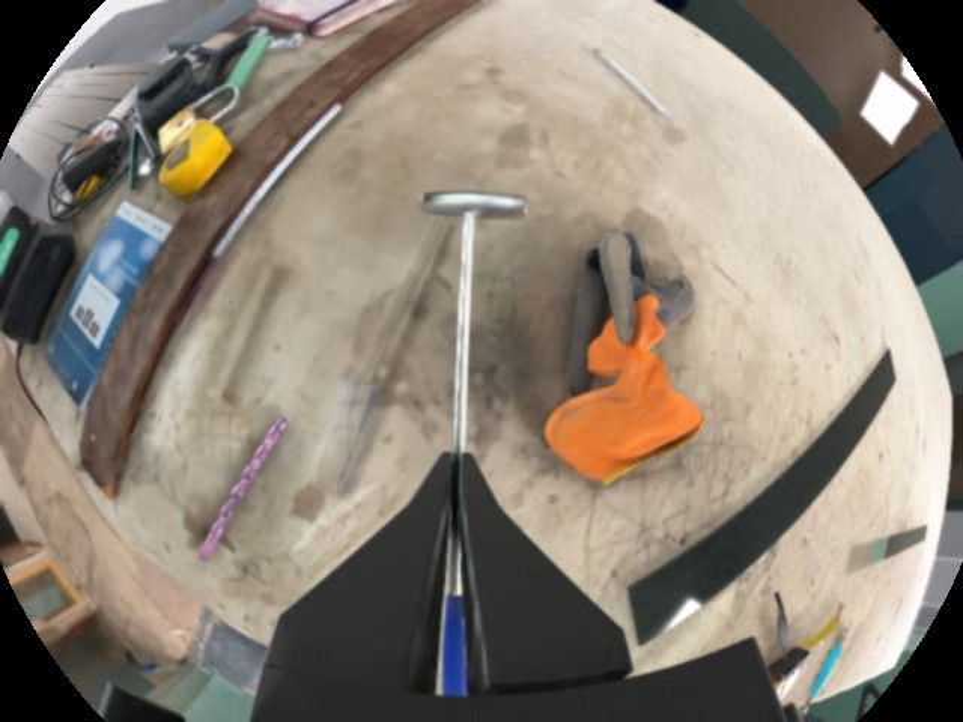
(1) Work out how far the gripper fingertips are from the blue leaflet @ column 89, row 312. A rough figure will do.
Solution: It's 34 cm.
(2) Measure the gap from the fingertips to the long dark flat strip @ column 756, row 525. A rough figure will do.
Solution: Distance is 32 cm.
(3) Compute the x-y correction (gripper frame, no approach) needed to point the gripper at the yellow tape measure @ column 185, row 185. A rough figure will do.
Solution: It's 23 cm left and 11 cm up in the gripper's frame.
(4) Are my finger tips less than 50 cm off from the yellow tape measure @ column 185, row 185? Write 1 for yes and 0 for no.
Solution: 1
